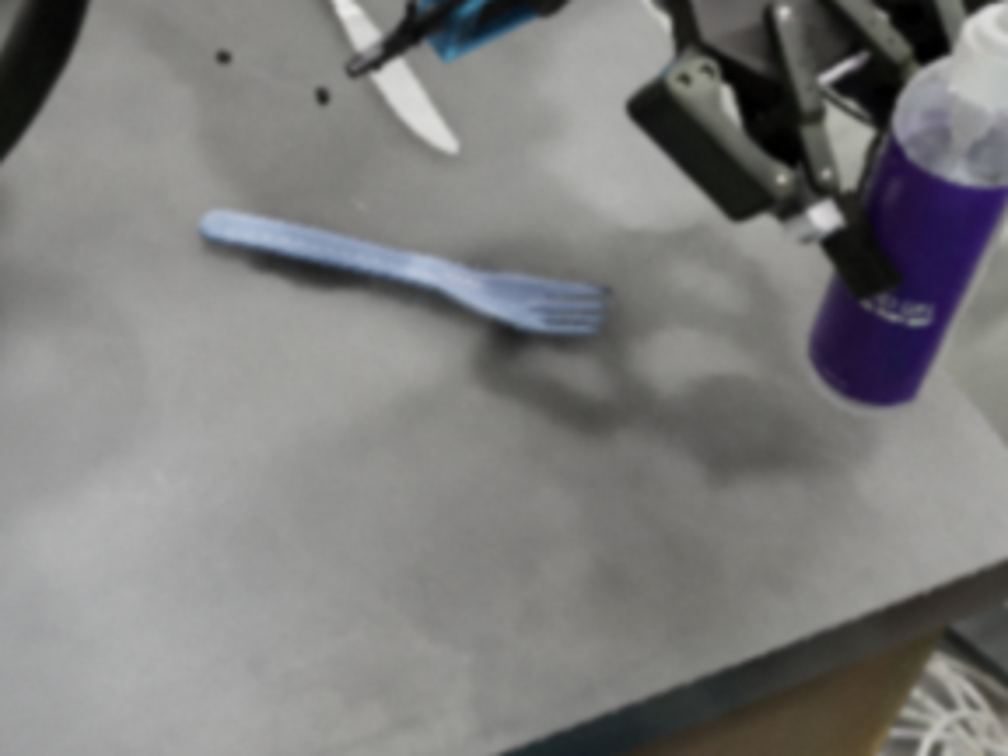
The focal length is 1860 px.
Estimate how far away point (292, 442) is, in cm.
71.5
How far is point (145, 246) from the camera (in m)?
0.782
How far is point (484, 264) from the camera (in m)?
0.785
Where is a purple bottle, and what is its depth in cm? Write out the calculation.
Position in the image: (974, 152)
Endpoints: (864, 211), (984, 269)
Span in pixels = √((984 − 864)² + (269 − 211)²) = 133 px
Physical span ≈ 4.5 cm
Depth = focal length × physical span / span in pixels = 1860 × 4.5 / 133 = 62.9 cm
